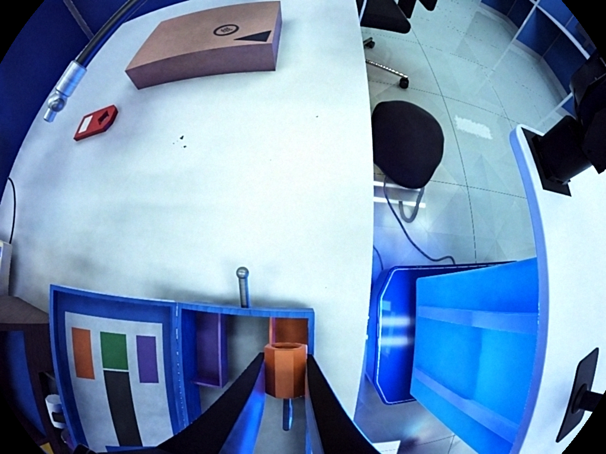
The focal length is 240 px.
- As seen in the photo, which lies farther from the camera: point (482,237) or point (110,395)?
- point (482,237)
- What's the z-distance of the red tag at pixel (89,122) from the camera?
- approximately 175 mm
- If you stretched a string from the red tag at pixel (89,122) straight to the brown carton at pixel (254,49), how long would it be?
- approximately 209 mm
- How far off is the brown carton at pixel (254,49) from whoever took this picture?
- approximately 160 mm
